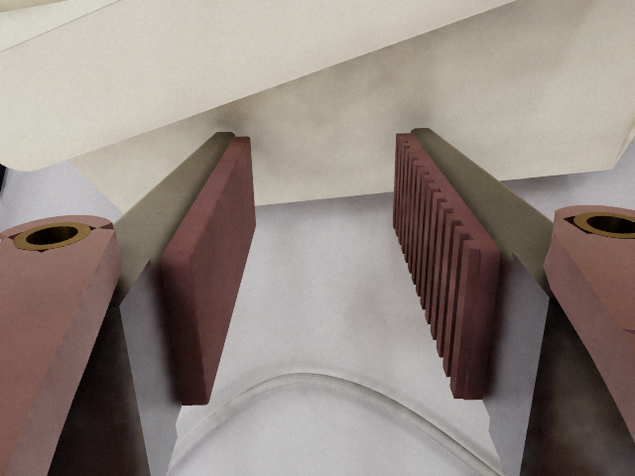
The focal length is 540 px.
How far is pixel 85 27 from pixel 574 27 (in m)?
0.073

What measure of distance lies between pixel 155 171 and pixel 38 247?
3.43 inches

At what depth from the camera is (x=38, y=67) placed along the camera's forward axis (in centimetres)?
8.0

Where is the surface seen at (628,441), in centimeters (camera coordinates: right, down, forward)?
(2.8, 1.8, 4.8)

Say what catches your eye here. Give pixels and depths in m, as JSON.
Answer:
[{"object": "off-white cable", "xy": [320, 381], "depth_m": 0.152}]

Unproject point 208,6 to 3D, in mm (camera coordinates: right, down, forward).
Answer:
(-15, -31, 73)

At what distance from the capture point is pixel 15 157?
0.288ft

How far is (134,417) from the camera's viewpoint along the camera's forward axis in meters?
0.048

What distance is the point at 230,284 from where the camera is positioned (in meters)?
0.080

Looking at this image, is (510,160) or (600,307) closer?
(600,307)

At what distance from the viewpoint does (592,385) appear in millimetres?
46

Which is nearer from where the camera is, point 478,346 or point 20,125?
point 478,346

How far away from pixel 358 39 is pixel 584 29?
0.040 meters

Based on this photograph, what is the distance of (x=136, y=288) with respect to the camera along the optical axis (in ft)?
0.157

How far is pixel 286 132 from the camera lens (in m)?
0.109

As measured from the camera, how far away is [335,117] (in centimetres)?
10.4

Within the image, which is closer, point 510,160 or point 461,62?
point 461,62

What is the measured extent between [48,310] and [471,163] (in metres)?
0.065
